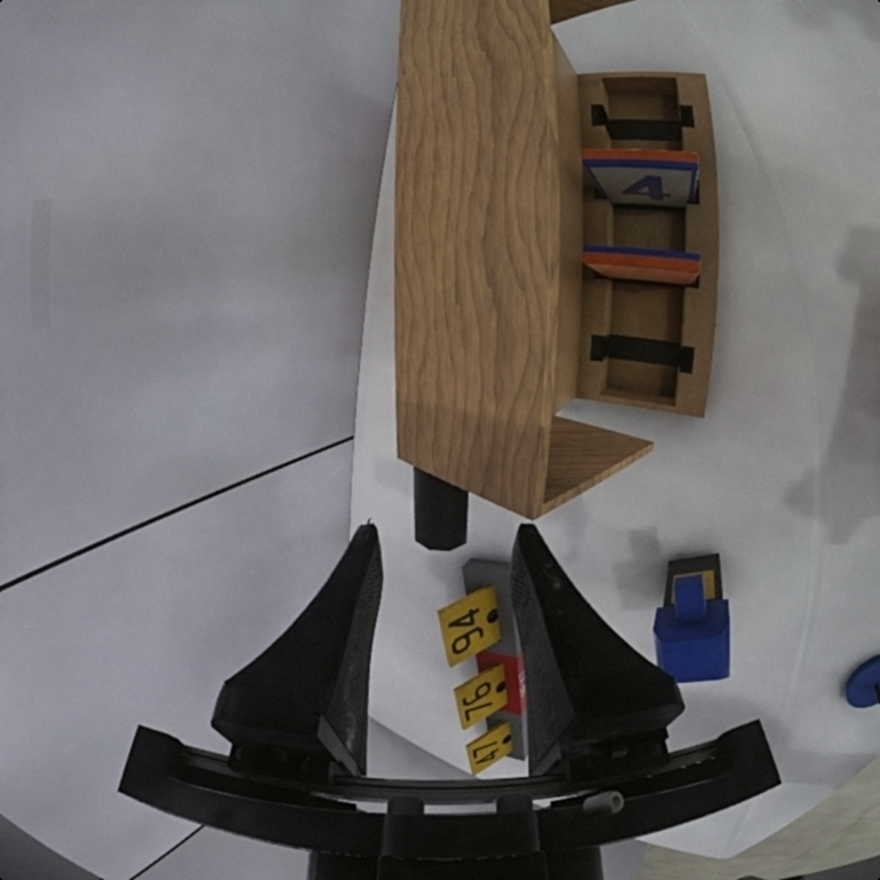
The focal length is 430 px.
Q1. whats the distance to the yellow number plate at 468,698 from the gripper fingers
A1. 26.0 centimeters

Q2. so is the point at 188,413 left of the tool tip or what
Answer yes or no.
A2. Yes

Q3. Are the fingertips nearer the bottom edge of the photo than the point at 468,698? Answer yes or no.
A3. No

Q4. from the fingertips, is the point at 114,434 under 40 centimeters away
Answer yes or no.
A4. Yes

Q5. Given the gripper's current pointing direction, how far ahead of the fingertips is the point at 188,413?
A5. 9.7 centimeters

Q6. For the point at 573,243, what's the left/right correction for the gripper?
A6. 6.2 centimeters right

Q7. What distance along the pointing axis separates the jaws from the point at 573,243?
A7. 11.3 centimeters

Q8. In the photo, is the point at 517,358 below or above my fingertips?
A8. Above

